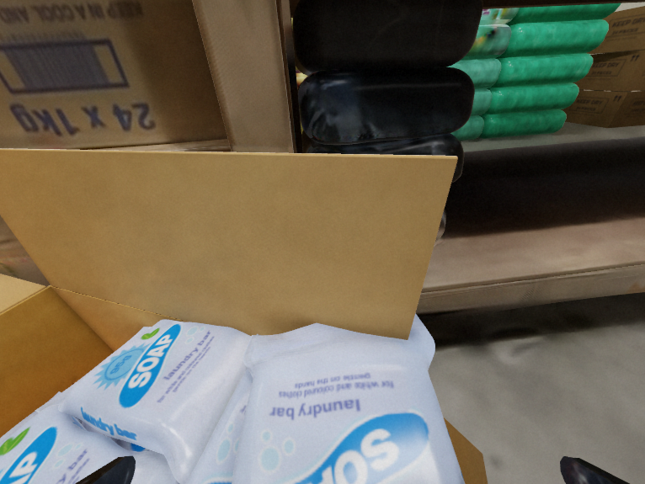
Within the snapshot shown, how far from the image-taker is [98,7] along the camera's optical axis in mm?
181

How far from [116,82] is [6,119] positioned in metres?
0.109

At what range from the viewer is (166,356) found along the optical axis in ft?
0.518

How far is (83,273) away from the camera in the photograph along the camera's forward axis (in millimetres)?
202

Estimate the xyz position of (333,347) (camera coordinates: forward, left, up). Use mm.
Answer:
(122, -6, -54)

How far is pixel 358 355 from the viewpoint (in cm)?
11.4

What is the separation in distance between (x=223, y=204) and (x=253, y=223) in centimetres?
1.8

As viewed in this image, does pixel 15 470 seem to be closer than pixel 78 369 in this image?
Yes

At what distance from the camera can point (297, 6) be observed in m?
0.217

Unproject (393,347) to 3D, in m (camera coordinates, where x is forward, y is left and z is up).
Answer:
(0.120, -0.036, -0.053)

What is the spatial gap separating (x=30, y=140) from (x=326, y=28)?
0.967 feet

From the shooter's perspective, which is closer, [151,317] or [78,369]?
[151,317]

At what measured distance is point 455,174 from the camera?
29.9 centimetres

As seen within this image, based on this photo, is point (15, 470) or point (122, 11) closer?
point (15, 470)

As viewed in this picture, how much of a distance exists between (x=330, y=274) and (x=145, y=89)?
0.783 feet

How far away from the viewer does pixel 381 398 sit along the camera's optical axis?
0.098m

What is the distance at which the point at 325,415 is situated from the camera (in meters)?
0.095
